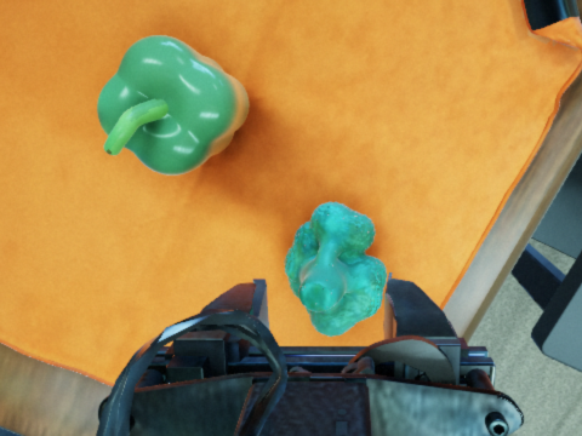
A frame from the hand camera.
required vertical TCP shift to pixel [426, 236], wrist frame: up 0.01 metres
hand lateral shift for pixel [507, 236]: right 0.09 metres
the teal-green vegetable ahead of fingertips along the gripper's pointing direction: 0.01 metres
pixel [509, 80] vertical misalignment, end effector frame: up 0.08 metres
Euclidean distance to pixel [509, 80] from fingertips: 0.13 metres
